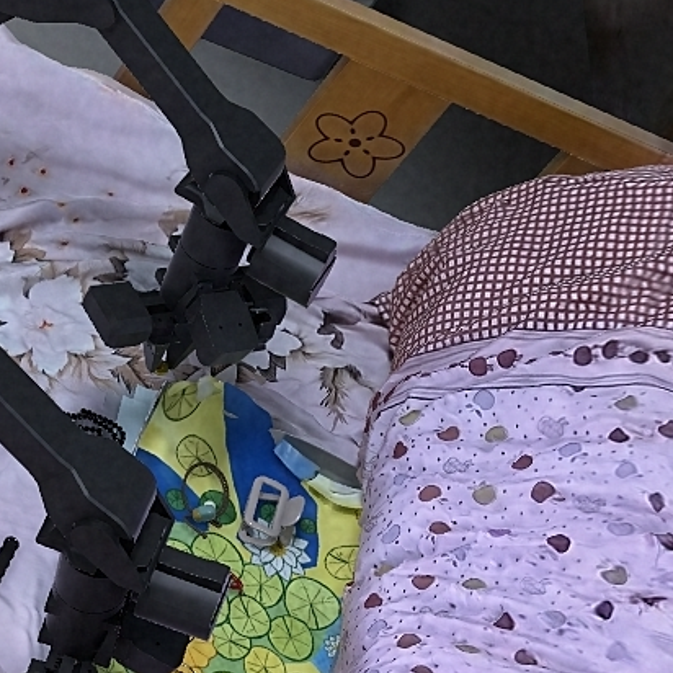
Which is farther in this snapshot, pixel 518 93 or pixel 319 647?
pixel 518 93

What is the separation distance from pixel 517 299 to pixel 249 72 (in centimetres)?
134.1

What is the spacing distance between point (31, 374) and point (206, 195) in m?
0.342

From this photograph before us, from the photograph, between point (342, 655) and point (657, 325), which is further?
point (657, 325)

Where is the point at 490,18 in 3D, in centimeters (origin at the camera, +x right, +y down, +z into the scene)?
(24.8, -51.1, 399.0)

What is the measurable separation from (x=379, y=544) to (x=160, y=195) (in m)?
0.501

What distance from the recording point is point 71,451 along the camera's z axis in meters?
1.807

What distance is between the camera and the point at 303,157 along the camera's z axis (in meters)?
2.670

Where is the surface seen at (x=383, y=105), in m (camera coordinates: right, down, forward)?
(0.049, -0.242, 2.603)

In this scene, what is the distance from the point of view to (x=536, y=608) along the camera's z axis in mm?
2136

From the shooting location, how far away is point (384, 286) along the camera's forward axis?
263.9 cm

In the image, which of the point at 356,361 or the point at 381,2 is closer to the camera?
the point at 356,361

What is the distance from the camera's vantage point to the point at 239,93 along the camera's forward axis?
3.610 m

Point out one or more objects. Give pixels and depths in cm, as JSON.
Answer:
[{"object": "brown hair tie", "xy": [201, 515], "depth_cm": 232.7}]

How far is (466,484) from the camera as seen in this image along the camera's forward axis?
225.3cm

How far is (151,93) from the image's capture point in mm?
2080

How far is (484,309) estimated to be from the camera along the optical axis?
7.921 ft

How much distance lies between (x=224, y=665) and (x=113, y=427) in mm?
261
